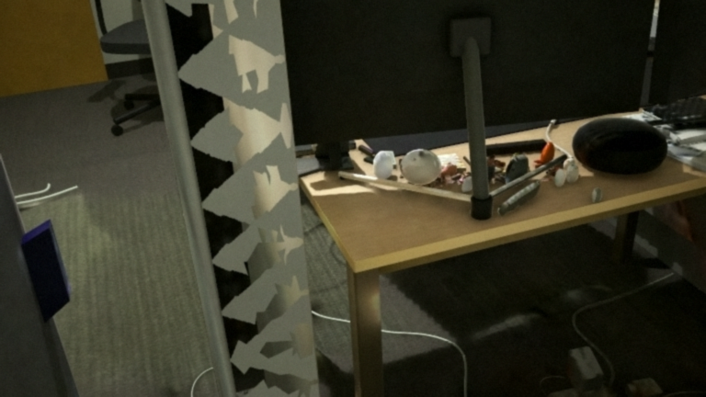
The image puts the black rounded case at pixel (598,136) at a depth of 137 cm.
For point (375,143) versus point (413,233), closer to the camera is point (413,233).
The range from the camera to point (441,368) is 199 cm.
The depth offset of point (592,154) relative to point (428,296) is -92 cm.
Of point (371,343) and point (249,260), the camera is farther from point (249,260).
